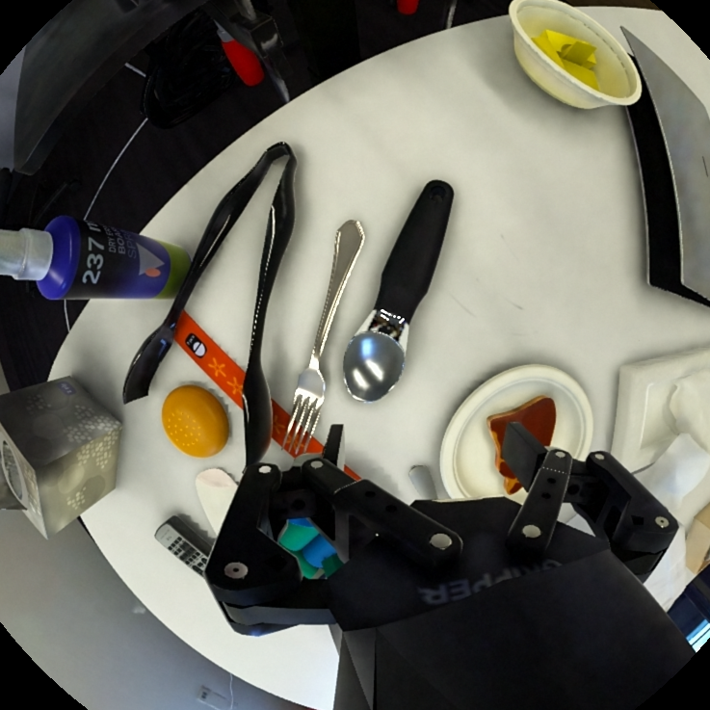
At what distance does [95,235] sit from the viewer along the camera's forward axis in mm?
131

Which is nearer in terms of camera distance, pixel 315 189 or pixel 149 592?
pixel 315 189

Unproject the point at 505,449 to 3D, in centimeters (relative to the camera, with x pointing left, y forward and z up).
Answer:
(-8.0, 14.9, -5.1)

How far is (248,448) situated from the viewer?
214mm

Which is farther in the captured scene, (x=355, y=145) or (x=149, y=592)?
(x=149, y=592)

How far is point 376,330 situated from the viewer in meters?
0.207

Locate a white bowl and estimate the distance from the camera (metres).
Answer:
(532, 64), 0.162 metres

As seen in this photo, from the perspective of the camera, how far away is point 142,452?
282 millimetres

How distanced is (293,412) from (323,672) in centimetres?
50.3

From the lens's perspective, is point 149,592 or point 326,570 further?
point 149,592

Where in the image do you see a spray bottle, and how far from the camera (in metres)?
(146,275), 0.186 metres

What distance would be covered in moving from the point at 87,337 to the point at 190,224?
0.622 ft

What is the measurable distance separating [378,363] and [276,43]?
10.30 inches

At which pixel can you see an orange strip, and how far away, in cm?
[190, 335], 25.1 cm

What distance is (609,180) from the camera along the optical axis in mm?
203

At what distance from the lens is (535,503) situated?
0.074 meters

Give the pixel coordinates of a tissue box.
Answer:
(70, 437)

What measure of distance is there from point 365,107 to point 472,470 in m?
0.338

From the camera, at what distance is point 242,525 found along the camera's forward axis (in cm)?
7.5

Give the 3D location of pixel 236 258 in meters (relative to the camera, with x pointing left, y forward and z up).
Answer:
(0.101, 0.243, 0.081)

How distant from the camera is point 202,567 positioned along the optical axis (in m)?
0.276
